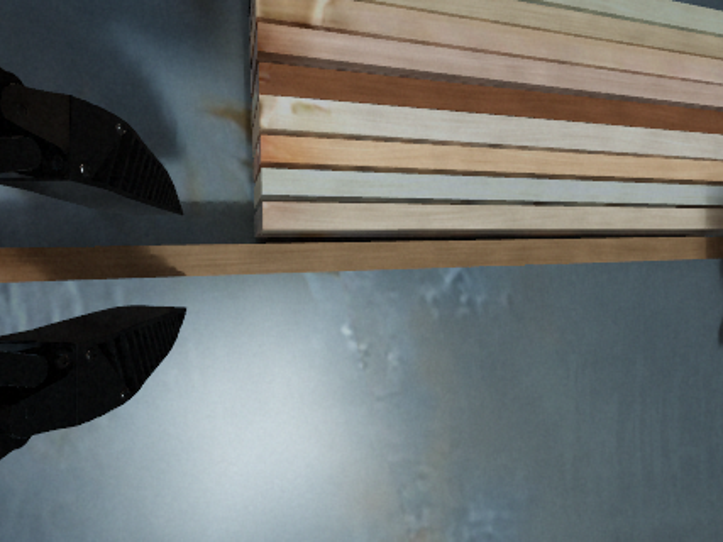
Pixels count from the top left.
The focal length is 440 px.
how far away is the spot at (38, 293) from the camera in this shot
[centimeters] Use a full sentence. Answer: In camera coordinates, the spot at (38, 293) has a depth of 23.4 cm.
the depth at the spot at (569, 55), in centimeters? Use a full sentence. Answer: From the viewpoint of this photo, the spot at (569, 55) is 25.6 cm away.
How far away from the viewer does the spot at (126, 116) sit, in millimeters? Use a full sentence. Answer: Relative to the camera, the spot at (126, 116) sits at a depth of 245 mm.
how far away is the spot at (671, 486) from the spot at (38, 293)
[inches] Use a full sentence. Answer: A string stretched from the spot at (38, 293) to the spot at (671, 486) would measure 18.9 in.
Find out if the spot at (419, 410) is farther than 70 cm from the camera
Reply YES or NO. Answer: NO.
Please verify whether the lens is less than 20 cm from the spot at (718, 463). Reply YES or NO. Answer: NO.
